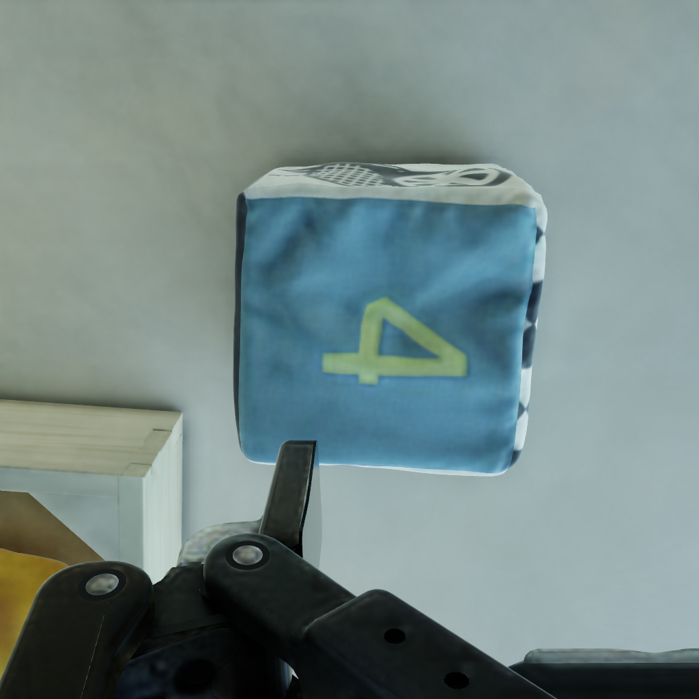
Seen from the camera, the surface at (381, 432) lies at a depth of 0.221 meters.
Seen from the camera, the fabric cube seen at (366, 315) lies at a depth of 0.214 meters.
Seen from the camera, the surface at (102, 24) lies at a depth of 0.270 meters.
Seen from the camera, the surface at (692, 69) lies at a depth of 0.271 meters.
